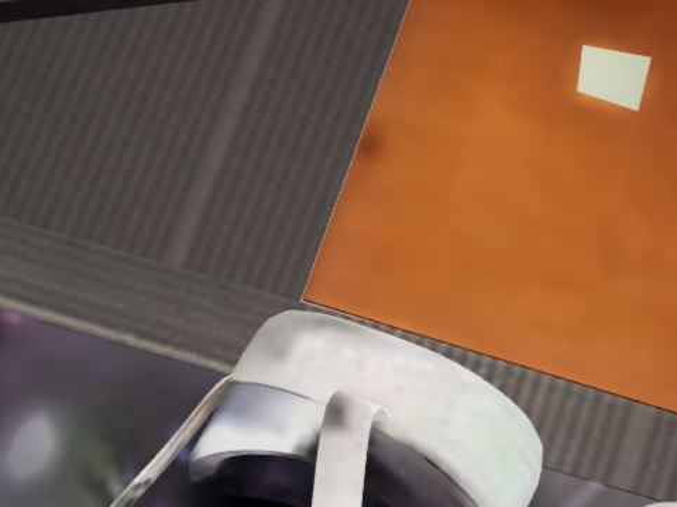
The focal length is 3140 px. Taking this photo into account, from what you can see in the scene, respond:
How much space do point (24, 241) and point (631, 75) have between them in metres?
0.542

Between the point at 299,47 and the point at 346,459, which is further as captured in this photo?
the point at 299,47

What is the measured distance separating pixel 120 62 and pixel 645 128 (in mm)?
458

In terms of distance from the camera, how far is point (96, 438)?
5.637 feet

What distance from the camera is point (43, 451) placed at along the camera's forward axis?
5.625 ft

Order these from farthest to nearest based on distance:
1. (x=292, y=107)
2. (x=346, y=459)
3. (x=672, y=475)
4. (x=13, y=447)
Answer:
1. (x=292, y=107)
2. (x=672, y=475)
3. (x=13, y=447)
4. (x=346, y=459)

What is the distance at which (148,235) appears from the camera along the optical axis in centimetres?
264.6

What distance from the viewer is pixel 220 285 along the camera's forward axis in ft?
8.608

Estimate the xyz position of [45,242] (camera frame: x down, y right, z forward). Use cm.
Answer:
(-0.9, -24.7, 264.3)

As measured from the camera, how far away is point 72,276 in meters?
2.628

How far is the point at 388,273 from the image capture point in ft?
8.614

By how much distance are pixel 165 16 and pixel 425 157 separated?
0.267 m

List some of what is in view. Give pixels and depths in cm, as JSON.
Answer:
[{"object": "headset", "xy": [323, 372], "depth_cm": 164.3}]

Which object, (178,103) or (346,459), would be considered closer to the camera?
(346,459)

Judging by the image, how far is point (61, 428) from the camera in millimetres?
1721

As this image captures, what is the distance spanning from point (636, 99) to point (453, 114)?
0.159m

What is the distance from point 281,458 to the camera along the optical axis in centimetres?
169.6

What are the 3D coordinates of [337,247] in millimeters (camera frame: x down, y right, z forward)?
(-5, -1, 2637)
